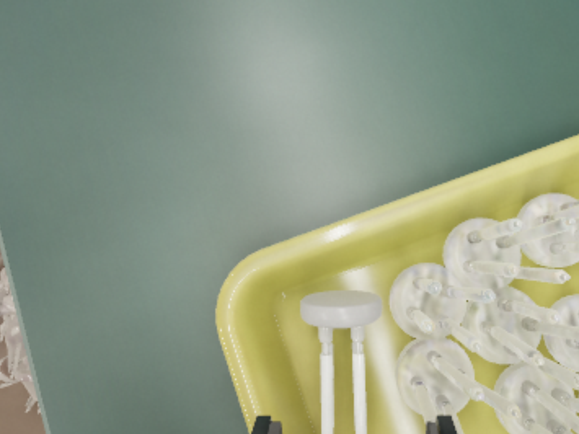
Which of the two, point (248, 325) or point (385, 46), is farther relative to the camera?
point (385, 46)

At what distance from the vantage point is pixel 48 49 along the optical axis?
25.7 centimetres

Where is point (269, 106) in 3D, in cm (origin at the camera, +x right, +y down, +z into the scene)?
(-0.9, -6.3, 23.3)

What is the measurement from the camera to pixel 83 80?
251 millimetres

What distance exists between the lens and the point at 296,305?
0.198m

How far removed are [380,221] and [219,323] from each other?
0.080 meters

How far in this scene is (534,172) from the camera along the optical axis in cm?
16.4

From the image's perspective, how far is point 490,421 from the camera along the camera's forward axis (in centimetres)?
17.7

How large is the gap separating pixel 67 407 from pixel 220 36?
21.7cm

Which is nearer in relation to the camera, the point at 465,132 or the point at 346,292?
the point at 346,292

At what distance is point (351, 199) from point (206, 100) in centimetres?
10.1

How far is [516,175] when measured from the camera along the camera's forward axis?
0.535ft

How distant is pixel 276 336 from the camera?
7.60 inches

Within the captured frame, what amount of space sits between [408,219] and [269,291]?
2.87 inches

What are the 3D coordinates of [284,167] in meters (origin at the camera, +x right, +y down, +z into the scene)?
(-0.001, -0.028, 0.227)

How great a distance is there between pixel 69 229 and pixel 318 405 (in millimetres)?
164

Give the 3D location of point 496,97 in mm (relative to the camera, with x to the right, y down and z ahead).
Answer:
(120, -69, 215)

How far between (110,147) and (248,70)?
8.9 centimetres

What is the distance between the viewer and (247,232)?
22.5 centimetres

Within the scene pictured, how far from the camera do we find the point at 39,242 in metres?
0.241
